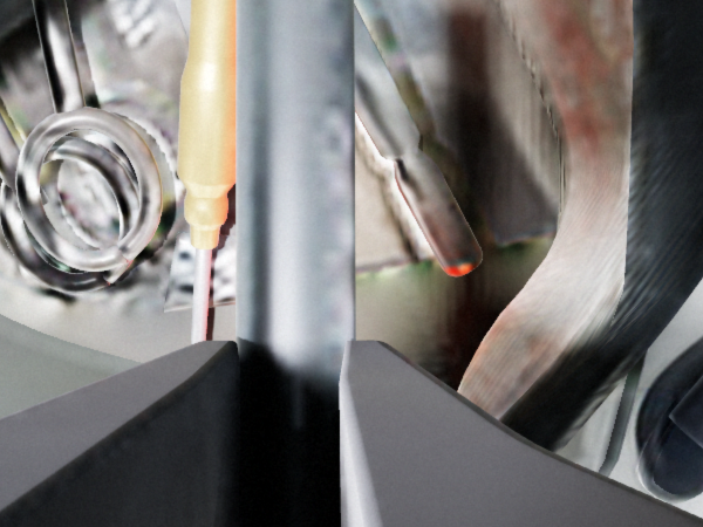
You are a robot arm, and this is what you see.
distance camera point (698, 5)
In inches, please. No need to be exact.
4 inches
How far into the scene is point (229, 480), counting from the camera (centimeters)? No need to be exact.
7 centimeters
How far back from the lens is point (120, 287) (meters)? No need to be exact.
0.19 meters
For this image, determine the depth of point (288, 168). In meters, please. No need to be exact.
0.07 meters
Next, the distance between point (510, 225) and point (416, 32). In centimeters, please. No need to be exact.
4 centimeters
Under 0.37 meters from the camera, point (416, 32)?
yes
